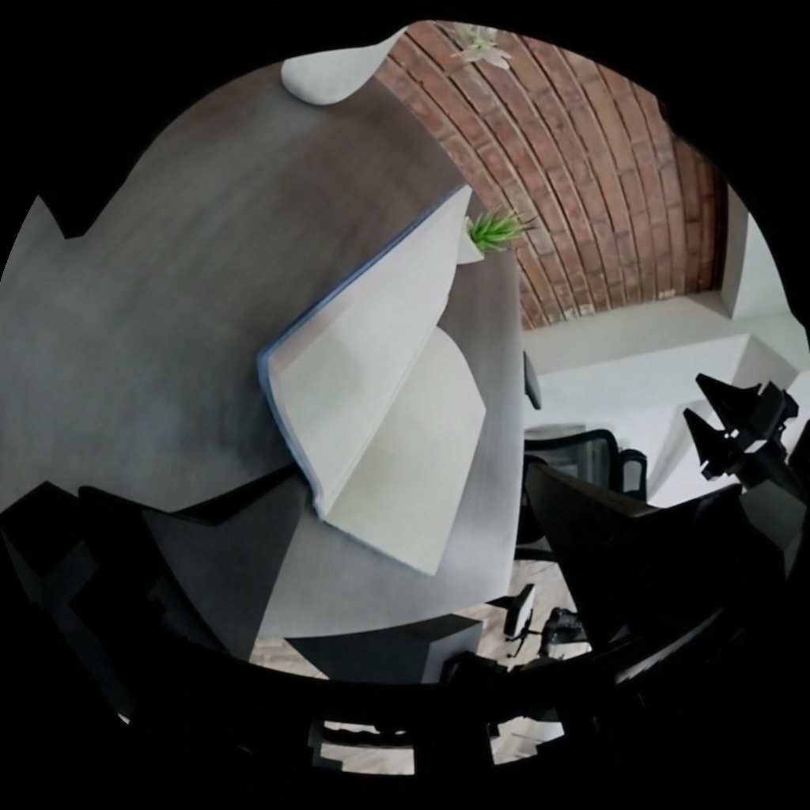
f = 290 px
I need the approach-axis distance from the fingertips to the open book seen at column 373, row 353.
Answer:
Roughly 0.013 m
Starting from the current fingertip position, how should the arm move in the gripper frame to reach the small green plant seen at column 467, row 251?
Answer:
Right by 0.083 m, up by 0.158 m and forward by 0.303 m
Is it a move to the right to line the TCP up with the spot at pixel column 389, row 176?
Answer:
No
In this picture, the open book seen at column 373, row 353 is left of the gripper or right?
Answer:
Left
